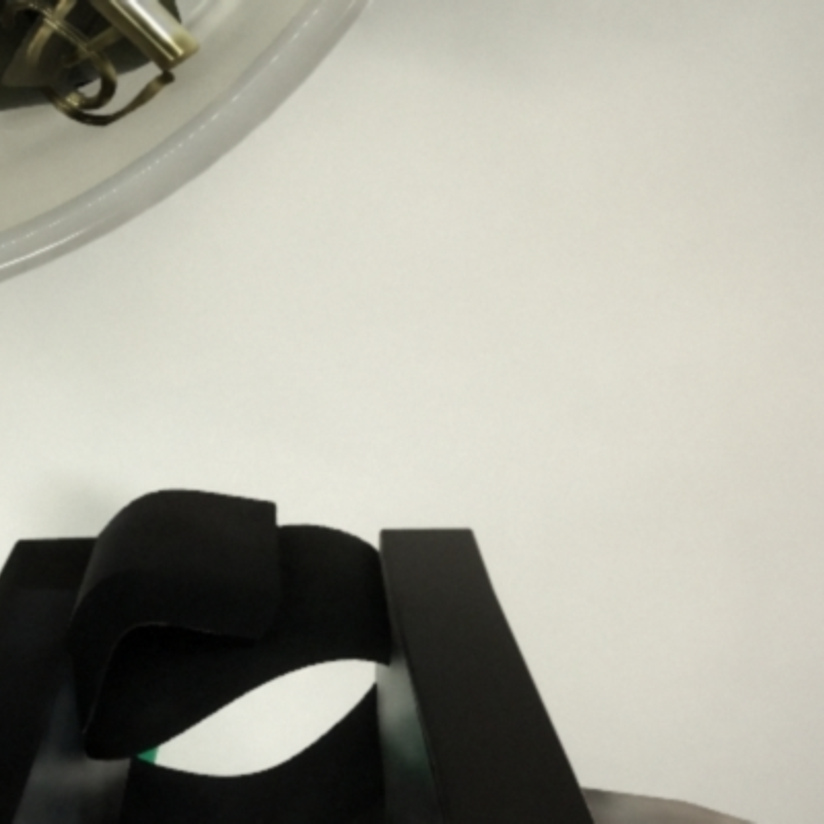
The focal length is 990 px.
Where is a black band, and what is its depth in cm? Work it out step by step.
Location: (155, 600)
Edges: (72, 656), (390, 656)
Size in pixels = 390 − 72 = 318 px
True size ≈ 2.0 cm
Distance = focal length × true size / size in pixels = 990 × 2.0 / 318 = 6.2 cm
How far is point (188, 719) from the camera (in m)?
0.062
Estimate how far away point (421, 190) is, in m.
0.148
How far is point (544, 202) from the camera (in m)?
0.148
